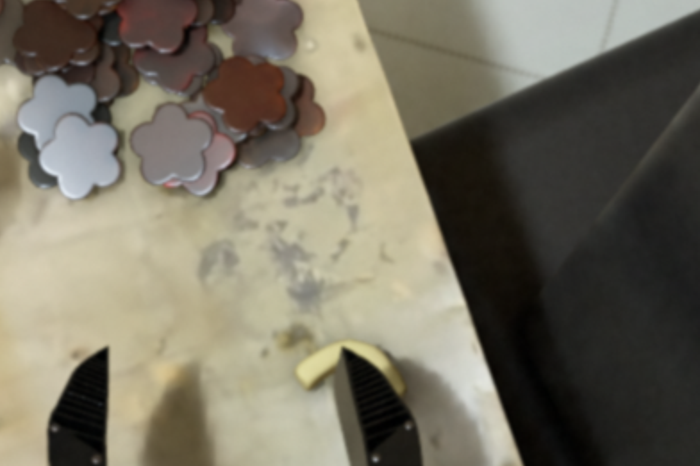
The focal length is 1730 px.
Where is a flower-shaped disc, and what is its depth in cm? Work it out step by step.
Position in the image: (88, 165)
Opposite edges: (57, 120), (109, 185)
Apparent size = sqrt((109 - 57)**2 + (185 - 120)**2) = 83 px
Real size ~ 4.1 cm
Distance = focal length * real size / apparent size = 1730 * 4.1 / 83 = 85.5 cm
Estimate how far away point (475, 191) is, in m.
1.202
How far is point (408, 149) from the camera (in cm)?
84.8
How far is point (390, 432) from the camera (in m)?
0.684
